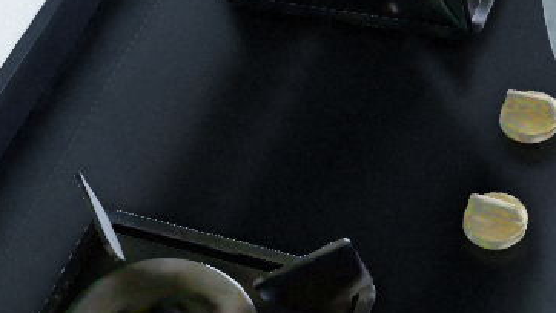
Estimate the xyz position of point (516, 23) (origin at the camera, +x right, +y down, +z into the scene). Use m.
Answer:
(0.183, -0.101, 0.921)

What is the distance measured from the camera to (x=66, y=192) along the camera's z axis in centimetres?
88.3

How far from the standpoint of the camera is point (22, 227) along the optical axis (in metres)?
0.868

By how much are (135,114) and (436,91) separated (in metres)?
0.229

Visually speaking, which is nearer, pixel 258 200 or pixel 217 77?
pixel 258 200

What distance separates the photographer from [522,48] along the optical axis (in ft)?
2.969

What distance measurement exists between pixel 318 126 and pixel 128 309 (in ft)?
0.703

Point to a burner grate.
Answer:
[340,264]

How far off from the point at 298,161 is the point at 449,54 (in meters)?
0.147

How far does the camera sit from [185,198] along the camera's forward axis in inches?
33.98

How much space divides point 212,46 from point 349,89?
122 mm

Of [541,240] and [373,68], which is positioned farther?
[373,68]

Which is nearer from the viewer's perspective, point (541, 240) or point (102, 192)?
point (541, 240)

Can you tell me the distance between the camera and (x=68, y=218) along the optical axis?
2.846ft

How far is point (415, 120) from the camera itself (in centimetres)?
87.7

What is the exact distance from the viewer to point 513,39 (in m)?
0.912

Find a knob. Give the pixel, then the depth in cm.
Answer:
[496, 224], 78.8 cm

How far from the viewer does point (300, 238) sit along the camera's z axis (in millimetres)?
827

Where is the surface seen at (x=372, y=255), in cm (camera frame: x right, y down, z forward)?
(6.4, 6.7, 81.0)
